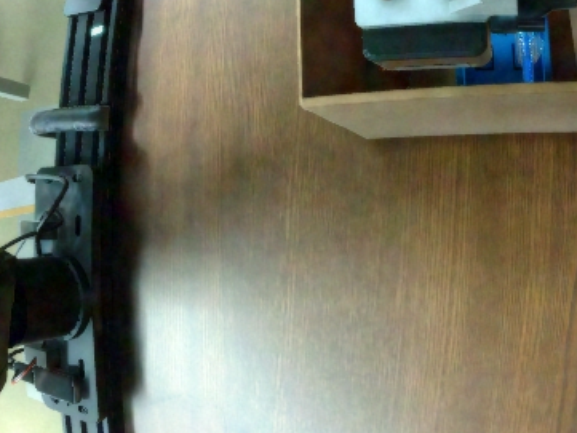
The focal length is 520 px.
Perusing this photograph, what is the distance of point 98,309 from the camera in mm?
370

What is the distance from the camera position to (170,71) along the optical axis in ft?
1.239

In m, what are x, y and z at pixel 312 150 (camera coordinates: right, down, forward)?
(0.015, -0.041, 0.329)

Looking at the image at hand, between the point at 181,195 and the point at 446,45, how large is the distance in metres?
0.254

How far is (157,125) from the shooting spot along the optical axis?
0.382 m

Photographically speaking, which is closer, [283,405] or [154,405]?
[283,405]

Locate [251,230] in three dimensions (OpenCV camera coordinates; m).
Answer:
(-0.024, 0.010, 0.347)

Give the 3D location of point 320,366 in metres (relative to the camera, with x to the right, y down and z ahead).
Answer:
(0.020, 0.097, 0.327)

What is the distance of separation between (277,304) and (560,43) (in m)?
0.240

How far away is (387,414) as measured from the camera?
0.308 metres

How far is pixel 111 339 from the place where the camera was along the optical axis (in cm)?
39.5

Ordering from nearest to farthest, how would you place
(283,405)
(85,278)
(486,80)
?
1. (486,80)
2. (283,405)
3. (85,278)

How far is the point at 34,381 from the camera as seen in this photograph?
379 mm

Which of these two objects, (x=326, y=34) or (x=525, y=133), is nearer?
(x=326, y=34)

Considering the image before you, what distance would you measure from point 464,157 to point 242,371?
8.05 inches

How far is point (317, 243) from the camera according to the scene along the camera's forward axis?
32.8 centimetres

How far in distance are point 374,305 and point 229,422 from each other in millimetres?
141

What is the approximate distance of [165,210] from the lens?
37.8 centimetres

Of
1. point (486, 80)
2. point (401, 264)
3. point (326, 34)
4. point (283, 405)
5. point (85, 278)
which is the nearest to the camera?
point (326, 34)

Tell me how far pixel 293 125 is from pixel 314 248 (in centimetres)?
8.0

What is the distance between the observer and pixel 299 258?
13.11 inches

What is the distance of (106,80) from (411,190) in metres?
0.244

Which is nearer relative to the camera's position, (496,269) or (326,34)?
(326,34)
